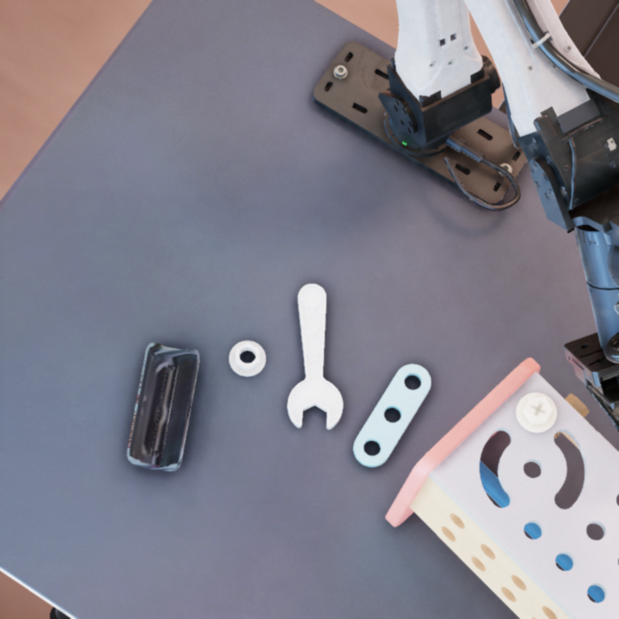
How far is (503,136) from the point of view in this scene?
75.31 inches

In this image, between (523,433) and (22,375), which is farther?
(22,375)

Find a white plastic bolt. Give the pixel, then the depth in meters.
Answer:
(534, 405), 1.677 meters

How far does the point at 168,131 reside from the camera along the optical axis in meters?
1.914

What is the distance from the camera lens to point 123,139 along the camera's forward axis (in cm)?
191.1

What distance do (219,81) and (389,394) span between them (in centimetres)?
33.6

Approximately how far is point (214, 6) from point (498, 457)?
49.8cm

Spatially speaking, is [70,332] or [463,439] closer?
[463,439]

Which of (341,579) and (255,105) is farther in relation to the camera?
(255,105)

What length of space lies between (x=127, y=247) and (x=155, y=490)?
22.5 centimetres

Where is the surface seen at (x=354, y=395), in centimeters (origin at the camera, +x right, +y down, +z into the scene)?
(3.9, 7.6, 184.7)

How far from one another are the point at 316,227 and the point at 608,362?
1.294ft

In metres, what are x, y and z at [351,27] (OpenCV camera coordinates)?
(0.039, -0.262, 1.951)

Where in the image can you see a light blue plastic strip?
(398,401)

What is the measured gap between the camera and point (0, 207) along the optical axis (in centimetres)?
188.8

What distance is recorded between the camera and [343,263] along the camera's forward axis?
6.176 feet

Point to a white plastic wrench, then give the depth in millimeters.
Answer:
[327, 394], 1840 millimeters

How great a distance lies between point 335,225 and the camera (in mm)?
1893

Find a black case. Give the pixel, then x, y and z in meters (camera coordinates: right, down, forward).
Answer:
(172, 396), at (-0.120, 0.077, 1.835)

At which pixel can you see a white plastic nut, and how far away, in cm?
(258, 361), 184.0 cm

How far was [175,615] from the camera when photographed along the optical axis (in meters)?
1.785

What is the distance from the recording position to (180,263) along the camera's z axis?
73.92 inches
